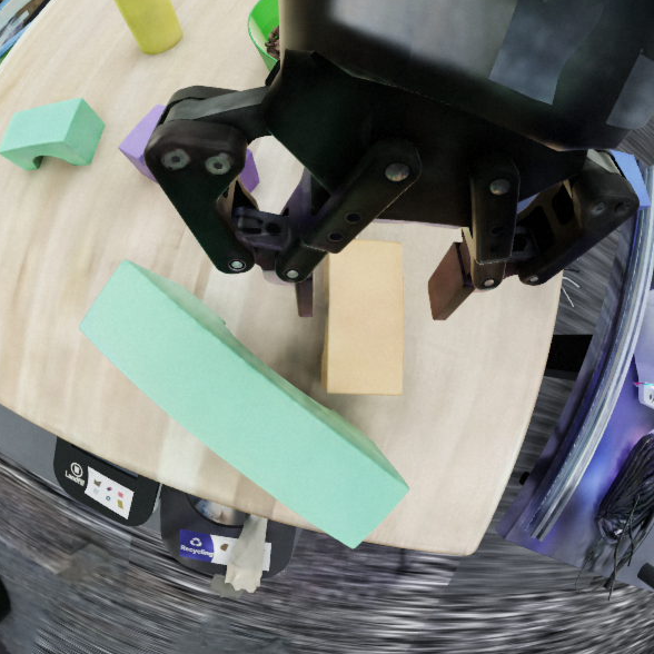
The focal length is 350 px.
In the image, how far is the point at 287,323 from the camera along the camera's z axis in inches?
8.05

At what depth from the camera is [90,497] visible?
60.6 centimetres

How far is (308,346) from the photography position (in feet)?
0.672

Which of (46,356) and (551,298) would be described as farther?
(551,298)

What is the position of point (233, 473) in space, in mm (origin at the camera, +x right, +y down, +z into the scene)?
(-57, 90, 198)

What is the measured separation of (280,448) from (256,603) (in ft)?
4.938

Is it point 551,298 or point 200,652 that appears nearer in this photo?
point 551,298

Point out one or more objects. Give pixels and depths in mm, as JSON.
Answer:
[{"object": "beige arch block", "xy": [369, 293], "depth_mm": 168}, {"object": "green arch block", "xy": [60, 128], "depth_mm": 158}, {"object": "yellow cylinder block", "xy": [152, 22], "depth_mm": 170}, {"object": "long green block", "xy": [138, 339], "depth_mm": 123}]

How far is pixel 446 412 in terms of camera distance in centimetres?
21.1

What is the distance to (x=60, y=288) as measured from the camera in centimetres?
19.2

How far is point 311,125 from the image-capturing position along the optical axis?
66 mm

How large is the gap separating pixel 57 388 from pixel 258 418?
17.3 cm

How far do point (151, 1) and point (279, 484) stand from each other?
1.034 feet

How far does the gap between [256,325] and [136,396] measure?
9.0 centimetres

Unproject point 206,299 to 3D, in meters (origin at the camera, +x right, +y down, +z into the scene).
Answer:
(-0.072, -0.017, 0.201)

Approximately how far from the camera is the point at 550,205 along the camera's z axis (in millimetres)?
104

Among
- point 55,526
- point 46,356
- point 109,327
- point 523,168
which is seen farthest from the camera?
point 55,526

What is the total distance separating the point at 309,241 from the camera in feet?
0.313
